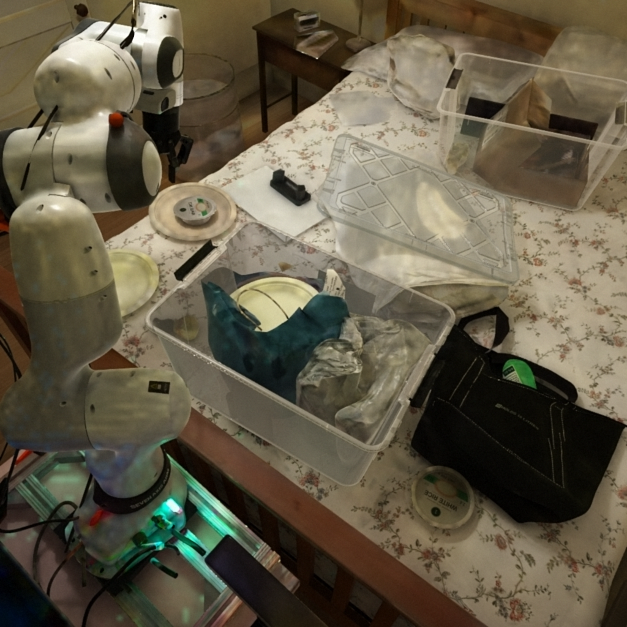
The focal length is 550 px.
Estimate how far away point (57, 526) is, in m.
0.997
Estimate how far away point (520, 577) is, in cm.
103.3
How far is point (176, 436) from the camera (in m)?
0.770
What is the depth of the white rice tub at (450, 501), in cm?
116.5
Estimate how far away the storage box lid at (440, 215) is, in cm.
147.9
